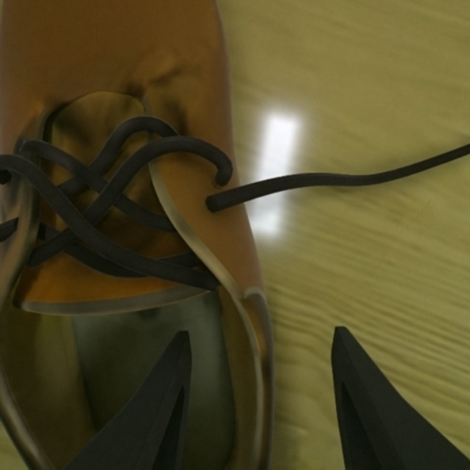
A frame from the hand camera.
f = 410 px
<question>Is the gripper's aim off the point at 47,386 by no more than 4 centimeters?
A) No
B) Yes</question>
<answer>A</answer>
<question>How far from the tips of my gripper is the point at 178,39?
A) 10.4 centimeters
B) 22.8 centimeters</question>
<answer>A</answer>
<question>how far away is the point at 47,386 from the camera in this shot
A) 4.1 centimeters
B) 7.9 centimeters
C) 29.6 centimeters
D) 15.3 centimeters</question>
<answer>D</answer>
